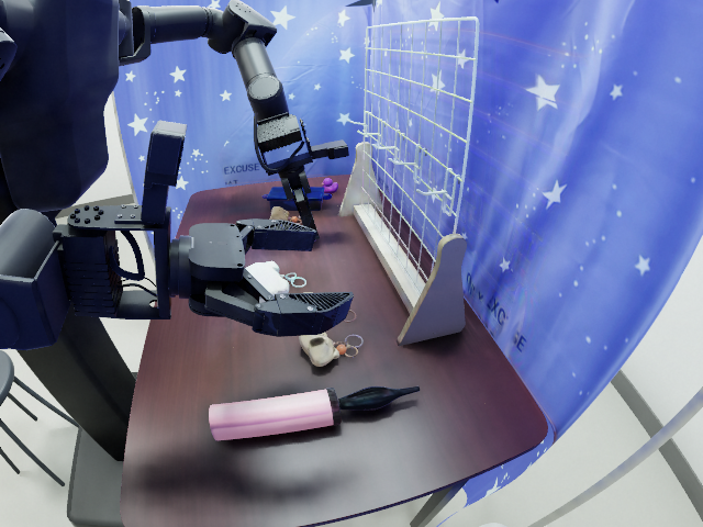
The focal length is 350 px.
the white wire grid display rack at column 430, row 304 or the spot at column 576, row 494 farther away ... the spot at column 576, row 494
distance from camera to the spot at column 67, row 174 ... 344 mm
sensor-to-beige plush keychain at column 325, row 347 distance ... 506 mm
